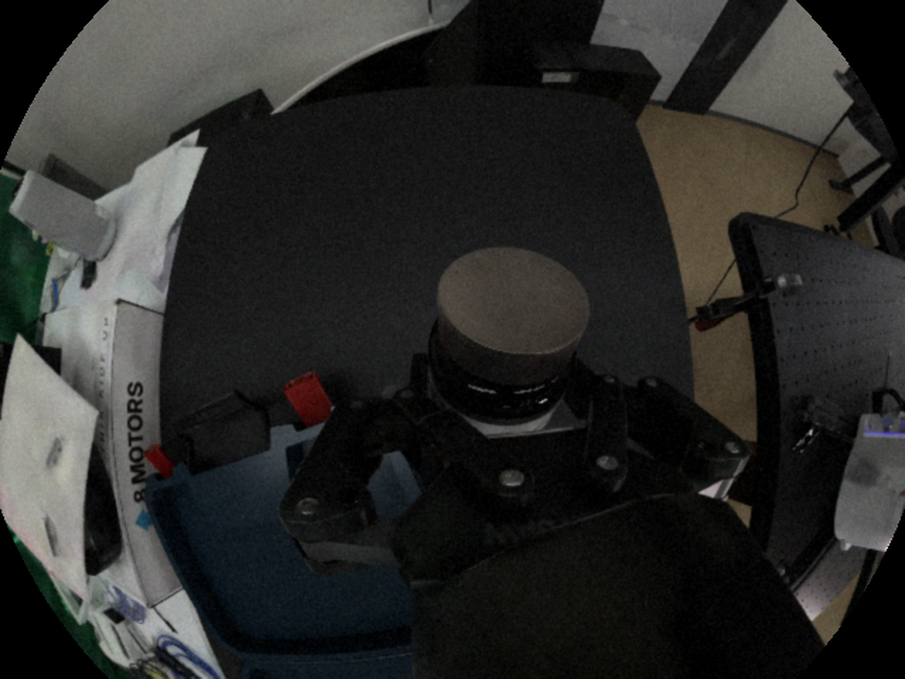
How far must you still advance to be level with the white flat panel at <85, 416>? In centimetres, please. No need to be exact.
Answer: 2 cm
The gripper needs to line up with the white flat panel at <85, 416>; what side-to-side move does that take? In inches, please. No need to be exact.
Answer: 16 in to the left
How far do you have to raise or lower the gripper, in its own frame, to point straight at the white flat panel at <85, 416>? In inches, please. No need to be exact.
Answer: 3 in down
